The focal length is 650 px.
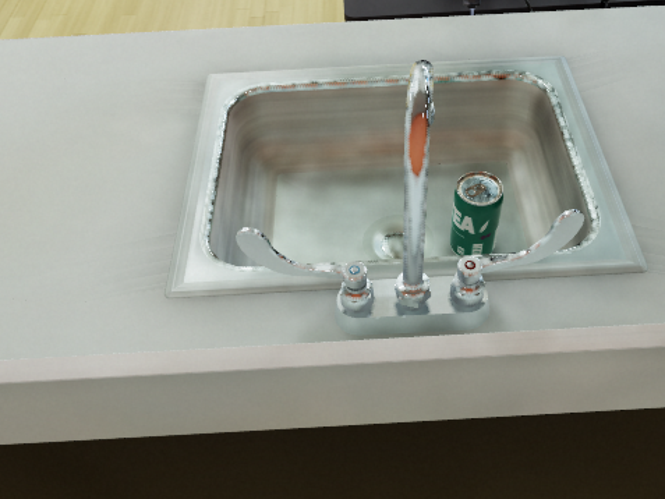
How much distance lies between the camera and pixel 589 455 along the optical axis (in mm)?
622

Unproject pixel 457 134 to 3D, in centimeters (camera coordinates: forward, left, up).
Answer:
(90.8, -17.9, 16.4)

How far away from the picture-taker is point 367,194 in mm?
879

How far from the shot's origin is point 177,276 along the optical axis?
66.9cm

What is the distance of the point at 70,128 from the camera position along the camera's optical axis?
0.837 m

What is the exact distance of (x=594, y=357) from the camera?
0.472 m

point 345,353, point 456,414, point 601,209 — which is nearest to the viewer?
point 345,353

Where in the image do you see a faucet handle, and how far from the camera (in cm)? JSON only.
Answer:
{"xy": [555, 240], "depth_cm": 56.2}

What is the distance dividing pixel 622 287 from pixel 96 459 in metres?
0.522

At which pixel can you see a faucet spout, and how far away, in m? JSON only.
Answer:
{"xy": [413, 184], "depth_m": 0.472}

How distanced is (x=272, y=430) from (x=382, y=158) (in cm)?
47.0

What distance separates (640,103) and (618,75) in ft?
0.196

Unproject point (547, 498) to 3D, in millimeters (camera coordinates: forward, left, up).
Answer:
(721, -244, -282)

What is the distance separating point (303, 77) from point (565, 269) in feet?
1.434

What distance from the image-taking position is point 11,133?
0.840 metres

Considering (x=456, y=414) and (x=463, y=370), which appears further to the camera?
(x=456, y=414)

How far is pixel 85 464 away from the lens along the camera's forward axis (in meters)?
0.616

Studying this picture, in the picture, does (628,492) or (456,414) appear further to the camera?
(628,492)

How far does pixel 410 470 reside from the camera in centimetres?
64.4

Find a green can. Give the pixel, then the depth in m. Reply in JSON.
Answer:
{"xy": [470, 223], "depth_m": 0.738}
